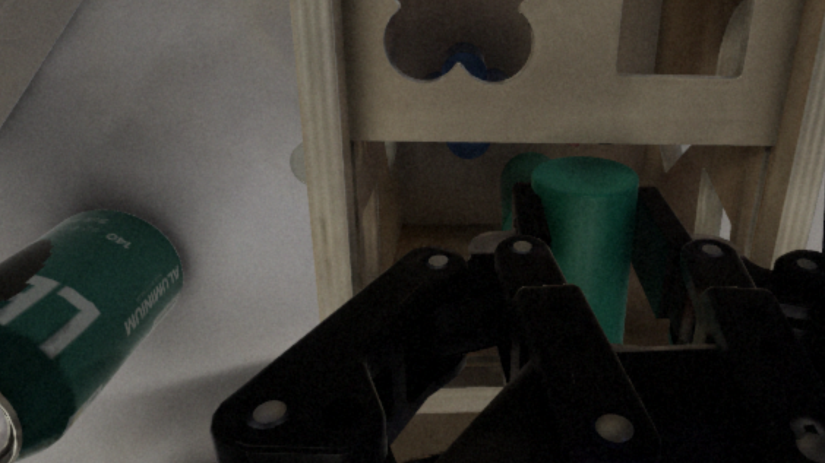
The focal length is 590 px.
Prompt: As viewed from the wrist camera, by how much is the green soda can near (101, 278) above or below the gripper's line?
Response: Shift 56 millimeters down to line up.

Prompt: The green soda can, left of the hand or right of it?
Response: Confirmed: left.

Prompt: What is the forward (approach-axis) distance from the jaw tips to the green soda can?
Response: 62 millimeters along the approach axis.

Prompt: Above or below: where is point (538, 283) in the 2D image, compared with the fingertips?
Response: Point (538, 283) appears below the fingertips in the 2D image.

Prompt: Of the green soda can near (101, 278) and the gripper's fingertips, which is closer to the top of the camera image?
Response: The gripper's fingertips are nearer the top of the camera image than the green soda can near (101, 278).

